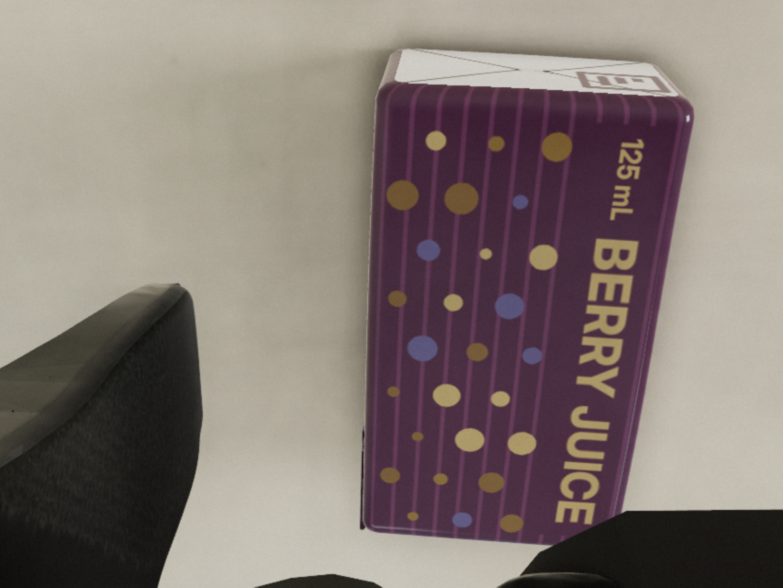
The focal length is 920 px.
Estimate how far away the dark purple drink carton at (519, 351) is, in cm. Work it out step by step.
True size ≈ 9.0 cm
Edge pixels: (507, 542), (538, 56)
Apparent size = √((538 − 507)² + (542 − 56)²) = 487 px
Depth = focal length × true size ÷ apparent size = 920 × 9.0 ÷ 487 = 17.0 cm
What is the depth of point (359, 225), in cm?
18.6
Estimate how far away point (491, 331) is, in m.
0.157
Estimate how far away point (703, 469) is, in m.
0.207
